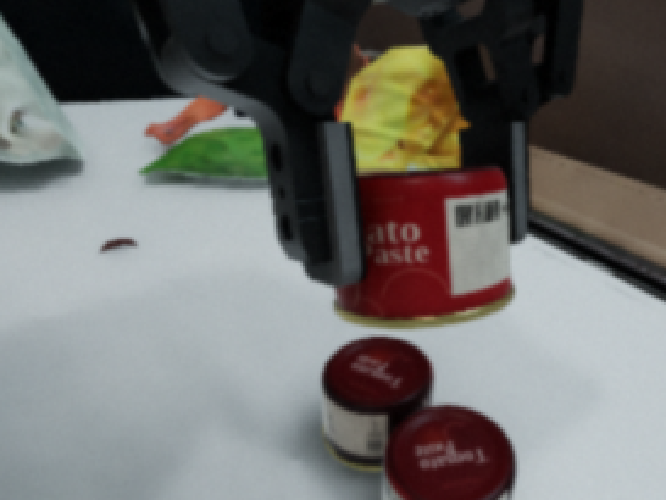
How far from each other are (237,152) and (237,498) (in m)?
0.38

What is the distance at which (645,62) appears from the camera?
399 millimetres

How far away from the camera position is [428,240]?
110 mm

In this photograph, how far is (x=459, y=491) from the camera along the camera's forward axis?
159 millimetres

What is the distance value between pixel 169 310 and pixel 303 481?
165 mm

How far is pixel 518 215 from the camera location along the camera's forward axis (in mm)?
135

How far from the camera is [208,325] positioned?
0.32m

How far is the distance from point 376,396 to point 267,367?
0.312ft

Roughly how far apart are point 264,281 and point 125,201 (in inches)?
8.30

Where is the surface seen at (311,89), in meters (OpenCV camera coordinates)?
(-0.002, -0.032, 0.101)

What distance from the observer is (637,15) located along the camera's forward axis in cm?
39.7

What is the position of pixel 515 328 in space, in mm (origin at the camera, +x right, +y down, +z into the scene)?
(125, 52, 293)

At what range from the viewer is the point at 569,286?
332mm

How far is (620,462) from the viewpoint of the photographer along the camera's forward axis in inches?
7.71

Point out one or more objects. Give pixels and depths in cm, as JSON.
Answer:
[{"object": "green packet", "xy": [245, 142], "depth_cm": 54.0}, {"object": "food can", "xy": [430, 223], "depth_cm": 10.9}]
